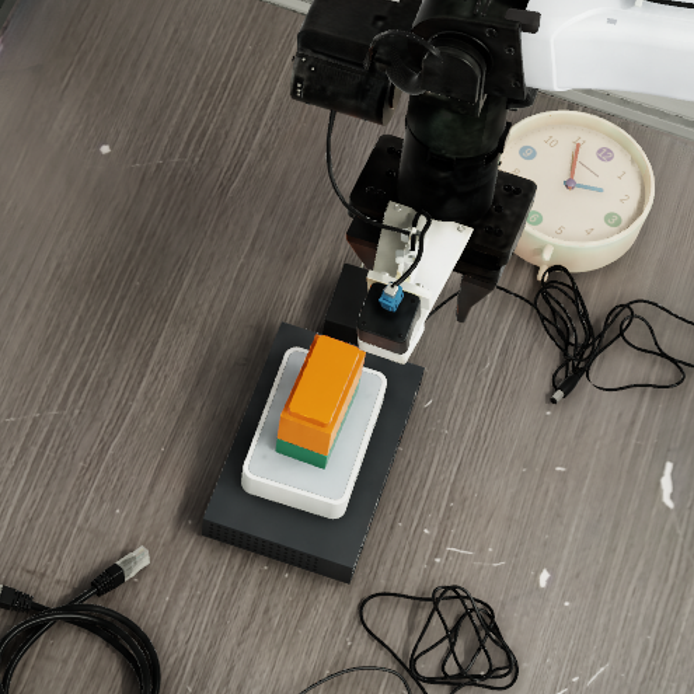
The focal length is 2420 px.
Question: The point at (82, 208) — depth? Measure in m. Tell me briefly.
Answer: 1.68 m or so.

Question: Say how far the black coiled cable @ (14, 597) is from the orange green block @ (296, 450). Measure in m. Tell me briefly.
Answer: Roughly 0.20 m.

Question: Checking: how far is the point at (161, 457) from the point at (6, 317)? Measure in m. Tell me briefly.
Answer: ~0.15 m

